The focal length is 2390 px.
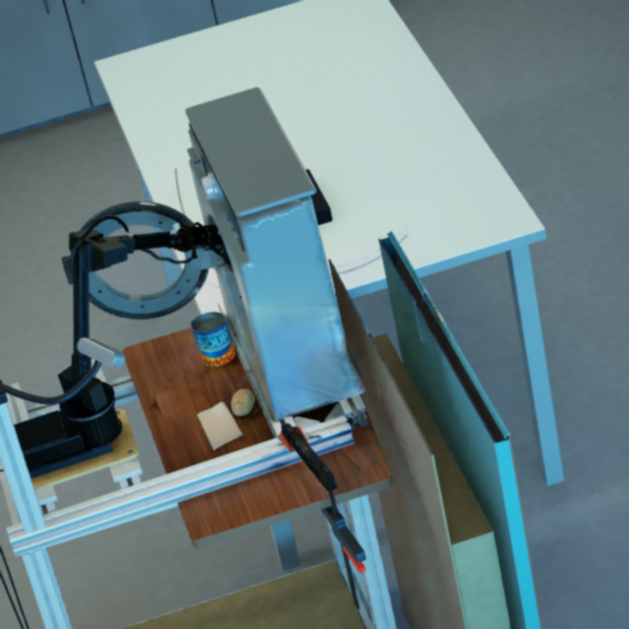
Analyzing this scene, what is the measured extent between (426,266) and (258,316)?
0.709 meters

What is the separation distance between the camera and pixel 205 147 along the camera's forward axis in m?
4.157

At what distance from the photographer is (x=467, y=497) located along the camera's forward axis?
4.093 m

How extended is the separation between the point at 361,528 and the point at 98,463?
1.695ft

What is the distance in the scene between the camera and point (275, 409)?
165.81 inches

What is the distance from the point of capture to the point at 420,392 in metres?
4.455

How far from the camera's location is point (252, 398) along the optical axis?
4.323 meters

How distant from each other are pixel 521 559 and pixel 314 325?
21.23 inches

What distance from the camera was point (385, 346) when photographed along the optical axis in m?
4.485

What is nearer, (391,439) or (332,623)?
(391,439)

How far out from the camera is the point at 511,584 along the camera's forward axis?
4104 millimetres

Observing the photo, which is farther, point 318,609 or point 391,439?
point 318,609

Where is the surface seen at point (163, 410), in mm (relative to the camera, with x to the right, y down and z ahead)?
(-277, 176, 4381)

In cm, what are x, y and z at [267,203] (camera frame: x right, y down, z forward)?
(-7.8, -18.4, 397.9)

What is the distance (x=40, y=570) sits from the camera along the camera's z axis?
423.4cm

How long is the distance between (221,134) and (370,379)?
53.1 cm

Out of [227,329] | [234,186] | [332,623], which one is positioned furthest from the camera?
[332,623]
